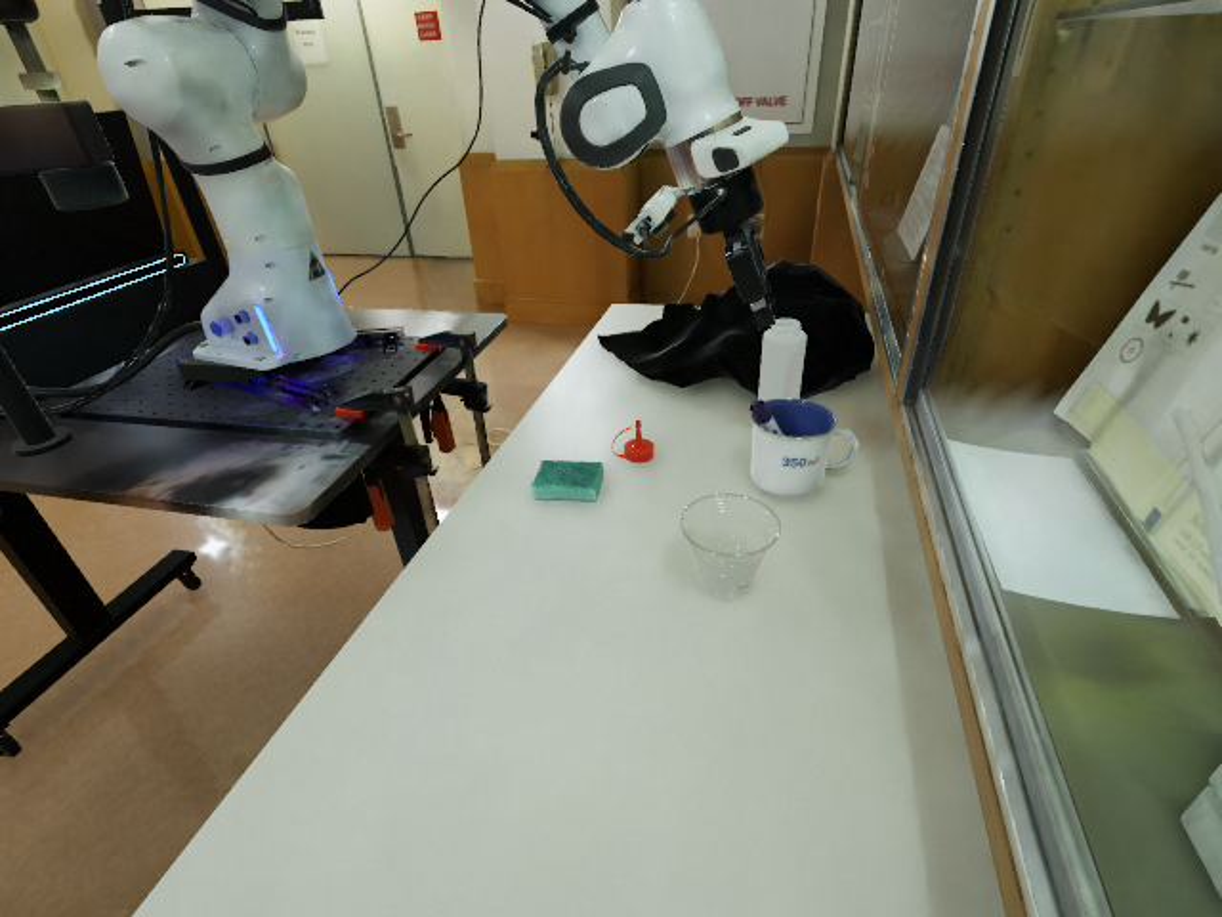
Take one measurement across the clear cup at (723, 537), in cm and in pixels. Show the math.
True size ≈ 9.9 cm
Opposite edges: (700, 581), (746, 495)
Size in the image = √((746 - 700)² + (581 - 495)²) = 98 px
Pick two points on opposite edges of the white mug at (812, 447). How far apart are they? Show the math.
True size ≈ 13.3 cm
Opposite edges: (752, 447), (857, 447)
Size in the image = 857 - 752 = 105 px
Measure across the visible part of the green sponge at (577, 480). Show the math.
True size ≈ 8.3 cm
Opposite edges: (534, 479), (601, 482)
Size in the image = √((601 - 534)² + (482 - 479)²) = 67 px
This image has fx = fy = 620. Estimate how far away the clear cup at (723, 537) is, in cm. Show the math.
Distance = focal length · true size / size in the image = 620 · 9.9 / 98 = 62.6 cm
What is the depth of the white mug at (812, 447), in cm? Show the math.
Distance = focal length · true size / size in the image = 620 · 13.3 / 105 = 78.5 cm
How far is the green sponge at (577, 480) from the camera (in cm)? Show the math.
Distance = focal length · true size / size in the image = 620 · 8.3 / 67 = 76.8 cm
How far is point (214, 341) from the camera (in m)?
0.871
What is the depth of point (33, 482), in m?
0.724
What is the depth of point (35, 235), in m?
0.912
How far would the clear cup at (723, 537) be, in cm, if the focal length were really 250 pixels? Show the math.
Distance = focal length · true size / size in the image = 250 · 9.9 / 98 = 25.3 cm
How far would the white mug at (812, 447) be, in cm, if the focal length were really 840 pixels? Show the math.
Distance = focal length · true size / size in the image = 840 · 13.3 / 105 = 106.4 cm
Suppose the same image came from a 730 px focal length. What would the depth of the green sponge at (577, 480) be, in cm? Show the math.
Distance = focal length · true size / size in the image = 730 · 8.3 / 67 = 90.4 cm
